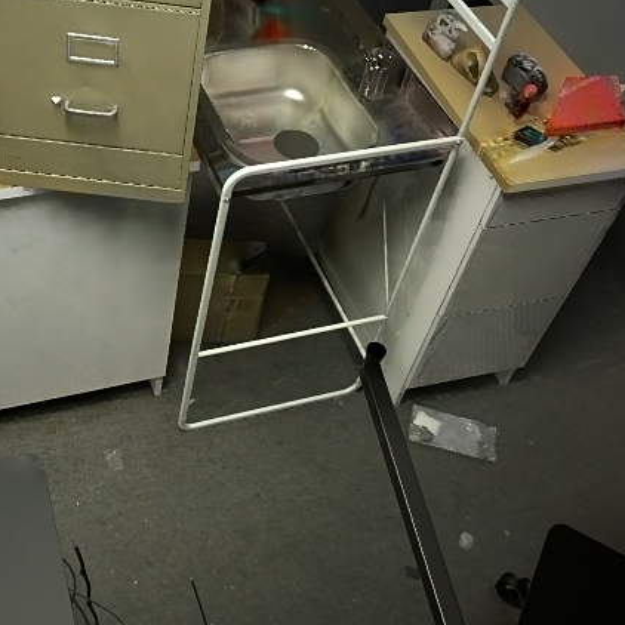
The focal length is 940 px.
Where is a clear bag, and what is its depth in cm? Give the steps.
Position in the image: (453, 433)
Endpoints: (410, 421), (494, 444)
Apparent span = √((494 - 410)² + (444 - 421)²) = 87 px
Physical span ≈ 24.0 cm
Depth = focal length × physical span / apparent span = 940 × 24.0 / 87 = 259.3 cm
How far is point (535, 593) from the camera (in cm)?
186.2
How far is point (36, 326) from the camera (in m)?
2.221
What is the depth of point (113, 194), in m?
1.849
